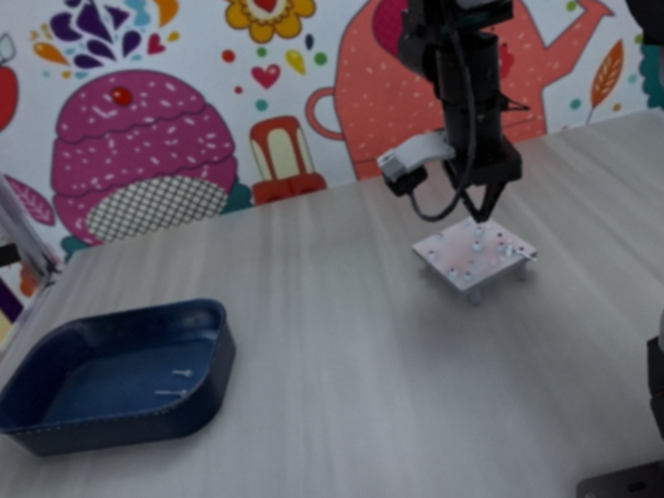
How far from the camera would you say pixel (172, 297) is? About 77.2 cm from the camera.
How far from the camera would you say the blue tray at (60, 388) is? About 67.1 cm from the camera.
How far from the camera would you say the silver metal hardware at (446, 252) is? About 63.6 cm from the camera.
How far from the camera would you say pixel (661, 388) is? About 32.1 cm from the camera.
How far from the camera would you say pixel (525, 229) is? About 69.3 cm from the camera.
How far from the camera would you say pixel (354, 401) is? About 54.2 cm from the camera.
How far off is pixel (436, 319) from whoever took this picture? Approximately 60.4 cm.
